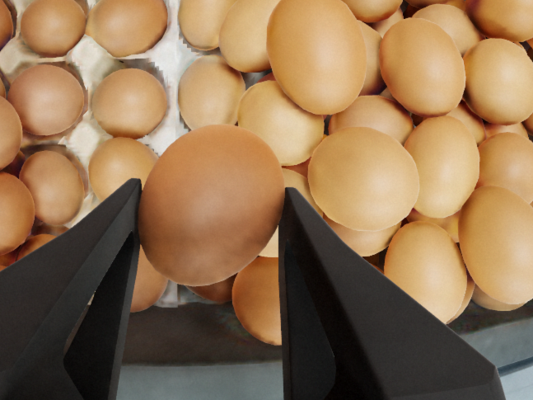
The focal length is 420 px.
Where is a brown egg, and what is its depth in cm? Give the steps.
Position in the image: (203, 186)
Opposite edges: (173, 281), (248, 130)
Span in the image = √((248 − 173)² + (281 − 130)²) = 169 px
Physical span ≈ 4.3 cm
Distance = focal length × physical span / span in the image = 420 × 4.3 / 169 = 10.7 cm
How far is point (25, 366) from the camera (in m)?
0.05
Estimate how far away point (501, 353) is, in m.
0.20
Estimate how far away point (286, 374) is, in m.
0.10
